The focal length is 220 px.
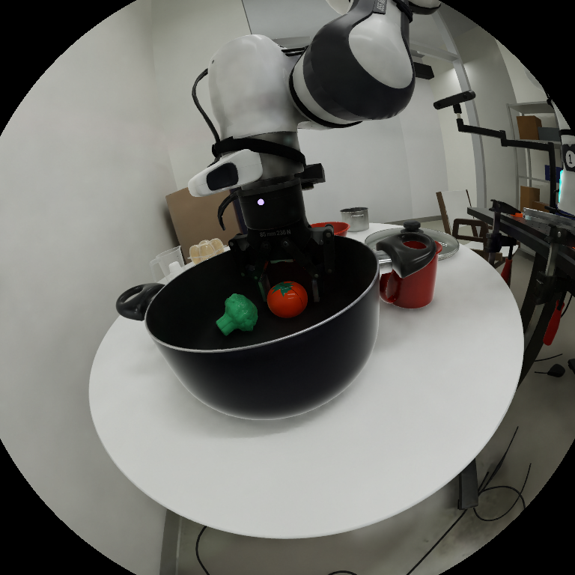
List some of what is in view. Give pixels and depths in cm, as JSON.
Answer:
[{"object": "steel pot", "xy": [360, 220], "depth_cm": 64.9}]

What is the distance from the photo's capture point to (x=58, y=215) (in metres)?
0.39

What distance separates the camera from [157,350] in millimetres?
312

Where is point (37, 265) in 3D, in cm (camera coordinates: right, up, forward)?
(-65.1, 5.8, 31.7)

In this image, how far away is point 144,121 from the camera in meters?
0.88

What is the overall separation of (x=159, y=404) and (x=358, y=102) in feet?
1.18

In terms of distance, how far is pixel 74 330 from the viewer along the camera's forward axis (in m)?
0.42

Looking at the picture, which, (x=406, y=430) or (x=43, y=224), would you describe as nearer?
(x=406, y=430)

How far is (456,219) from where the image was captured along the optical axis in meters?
1.15

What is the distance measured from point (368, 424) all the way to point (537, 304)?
334 millimetres

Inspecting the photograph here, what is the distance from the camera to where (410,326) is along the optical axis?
0.25 meters

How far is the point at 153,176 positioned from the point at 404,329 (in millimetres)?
1370

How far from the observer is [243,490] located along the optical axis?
0.12 metres

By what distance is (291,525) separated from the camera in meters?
0.09

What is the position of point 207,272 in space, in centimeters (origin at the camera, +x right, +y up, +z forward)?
(-11.7, 2.2, 31.3)

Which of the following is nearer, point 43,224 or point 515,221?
point 515,221

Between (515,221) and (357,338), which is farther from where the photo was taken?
(515,221)

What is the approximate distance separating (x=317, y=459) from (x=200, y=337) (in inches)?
8.72
